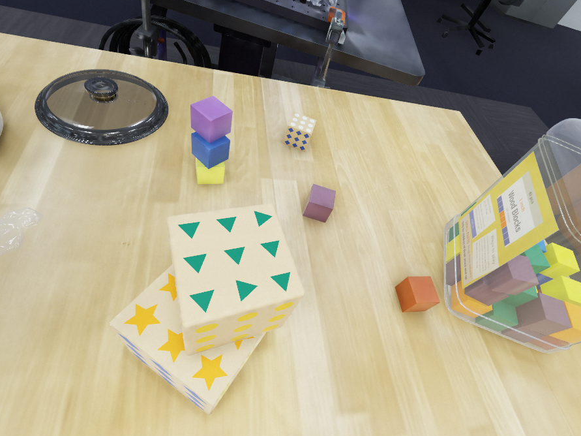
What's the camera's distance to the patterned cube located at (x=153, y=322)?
Roughly 17.3 centimetres
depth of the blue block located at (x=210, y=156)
Roughly 28.6 centimetres
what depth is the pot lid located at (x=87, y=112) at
Roughly 31.6 centimetres
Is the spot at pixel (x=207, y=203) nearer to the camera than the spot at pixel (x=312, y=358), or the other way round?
The spot at pixel (x=312, y=358)
